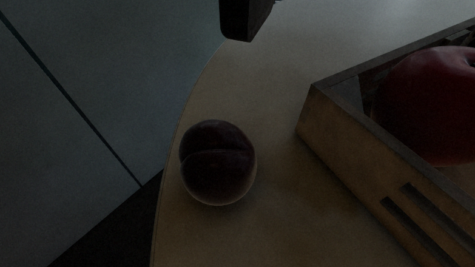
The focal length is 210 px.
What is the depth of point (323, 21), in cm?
32.0
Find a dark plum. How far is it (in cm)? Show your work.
Location: (213, 158)
Endpoints: (215, 118), (220, 205)
Size in pixels = √((220 - 215)² + (205 - 118)²) = 87 px
Real size ≈ 5.3 cm
Distance from the camera = focal length × real size / size in pixels = 210 × 5.3 / 87 = 12.8 cm
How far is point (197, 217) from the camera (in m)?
0.147
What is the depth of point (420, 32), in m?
0.288
